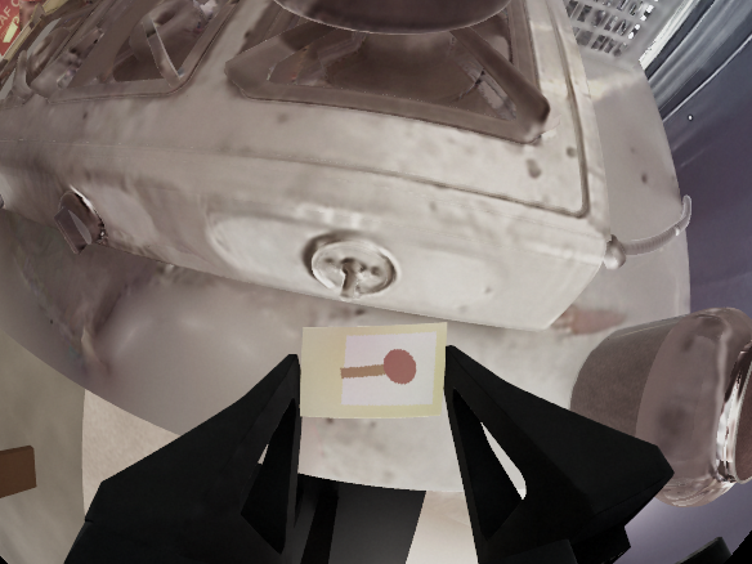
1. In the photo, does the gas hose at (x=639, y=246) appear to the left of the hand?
No
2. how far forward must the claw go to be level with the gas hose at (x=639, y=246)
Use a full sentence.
In the gripper's forward direction, the gap from the tips to the gas hose at (x=639, y=246) measures 7.5 centimeters.
